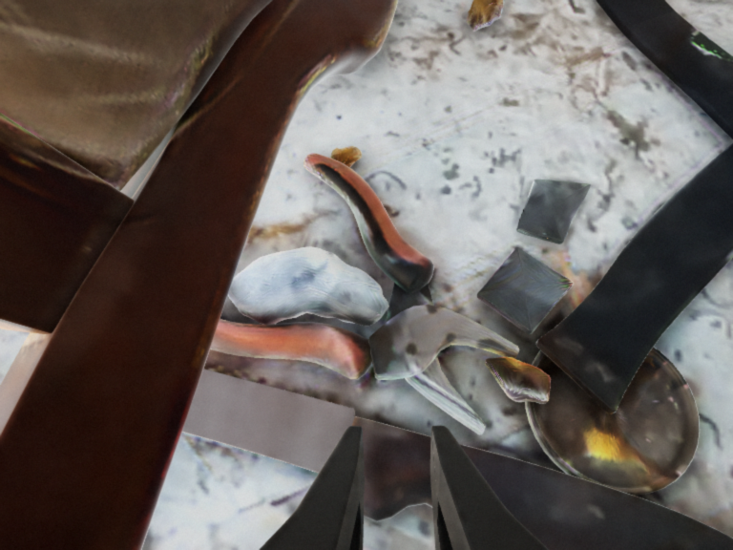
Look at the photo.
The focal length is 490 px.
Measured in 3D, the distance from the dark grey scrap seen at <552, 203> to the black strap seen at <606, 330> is 0.08 metres.
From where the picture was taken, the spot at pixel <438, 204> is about 0.27 metres away.
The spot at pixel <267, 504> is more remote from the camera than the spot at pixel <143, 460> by 0.06 metres.
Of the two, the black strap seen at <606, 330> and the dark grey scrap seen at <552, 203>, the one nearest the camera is the black strap.
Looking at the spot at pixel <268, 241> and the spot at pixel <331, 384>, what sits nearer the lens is the spot at pixel <331, 384>.
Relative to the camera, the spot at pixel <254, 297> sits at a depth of 0.24 metres.
